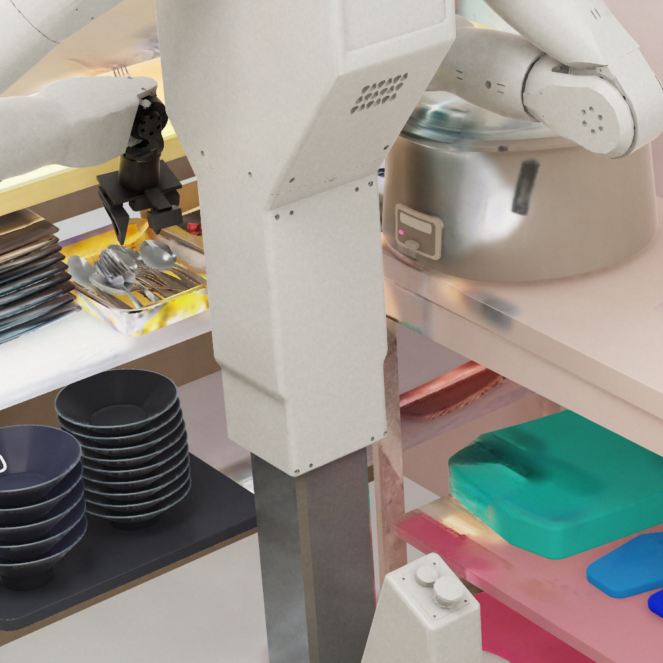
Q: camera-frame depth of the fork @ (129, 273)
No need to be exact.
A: 11 feet
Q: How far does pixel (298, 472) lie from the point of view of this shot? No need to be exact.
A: 10 feet
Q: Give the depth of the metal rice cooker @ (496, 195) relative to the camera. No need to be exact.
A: 10 feet
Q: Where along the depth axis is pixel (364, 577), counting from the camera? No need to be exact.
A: 10 feet
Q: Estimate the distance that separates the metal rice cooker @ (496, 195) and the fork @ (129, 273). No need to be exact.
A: 2 feet
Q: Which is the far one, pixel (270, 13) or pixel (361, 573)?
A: pixel (361, 573)
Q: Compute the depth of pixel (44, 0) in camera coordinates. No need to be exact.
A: 8 feet
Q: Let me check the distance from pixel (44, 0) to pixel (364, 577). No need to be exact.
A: 3 feet
